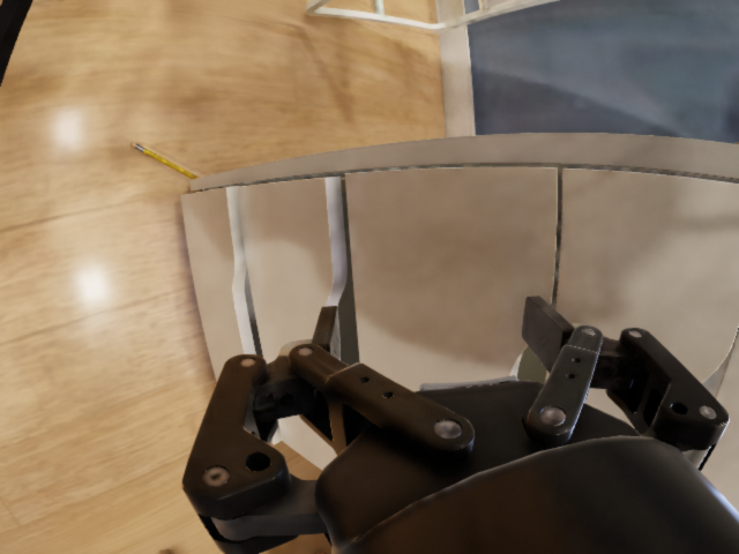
Pixel (527, 432) sits 73 millimetres from the camera.
Between pixel (13, 210) and pixel (163, 395), the one lying at greater depth is pixel (163, 395).
Seen from the camera, of pixel (122, 297) and pixel (229, 425) the further one is pixel (122, 297).
For pixel (298, 103) versus pixel (80, 418), closer to the camera is pixel (80, 418).
